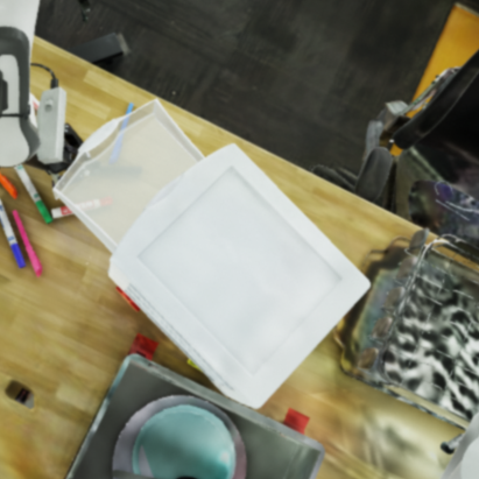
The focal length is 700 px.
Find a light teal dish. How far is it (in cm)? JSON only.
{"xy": [164, 443], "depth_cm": 129.8}
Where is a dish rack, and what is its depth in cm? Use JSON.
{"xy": [368, 363], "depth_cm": 125.5}
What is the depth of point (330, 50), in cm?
234.7
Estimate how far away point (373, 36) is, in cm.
238.1
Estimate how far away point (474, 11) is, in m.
2.460
